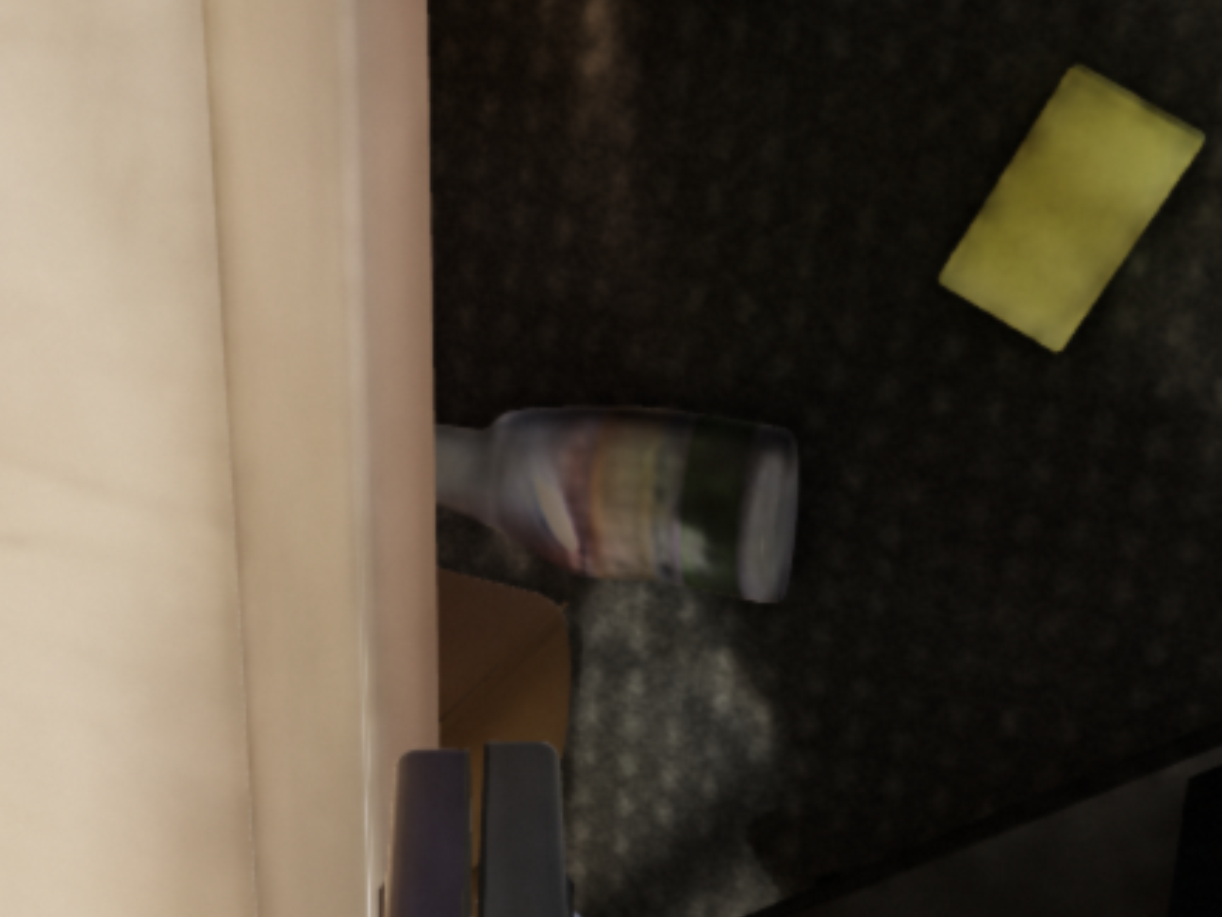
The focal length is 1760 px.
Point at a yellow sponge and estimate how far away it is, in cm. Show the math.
Pixel: (1110, 196)
Edge pixels: (1001, 319), (1140, 99)
Size in pixels = sqrt((1140 - 1001)^2 + (319 - 99)^2) = 260 px
True size ≈ 11.5 cm
Depth = focal length * true size / size in pixels = 1760 * 11.5 / 260 = 77.8 cm
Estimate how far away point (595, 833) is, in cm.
106.9
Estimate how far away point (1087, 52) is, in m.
0.810
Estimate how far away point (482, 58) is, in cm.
93.2
